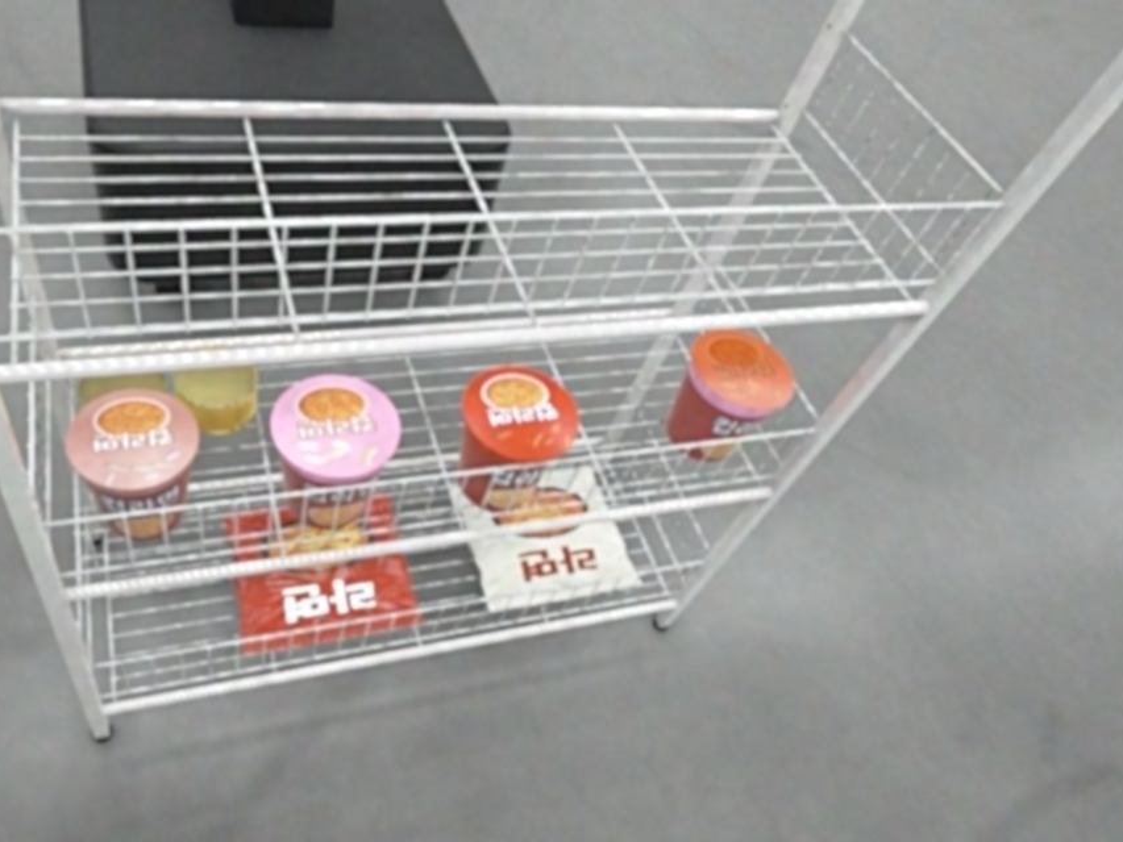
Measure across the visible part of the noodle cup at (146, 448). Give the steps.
Physical size ≈ 9.3 cm
Opposite edges: (70, 458), (198, 442)
Size in the image = √((198 - 70)² + (458 - 442)²) = 129 px
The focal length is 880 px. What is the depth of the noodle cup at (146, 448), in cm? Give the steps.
Distance = focal length × physical size / size in the image = 880 × 9.3 / 129 = 63.4 cm
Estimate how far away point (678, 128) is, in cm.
195.7
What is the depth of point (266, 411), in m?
1.251
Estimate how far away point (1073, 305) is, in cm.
180.3
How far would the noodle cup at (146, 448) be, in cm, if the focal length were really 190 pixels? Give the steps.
Distance = focal length × physical size / size in the image = 190 × 9.3 / 129 = 13.7 cm
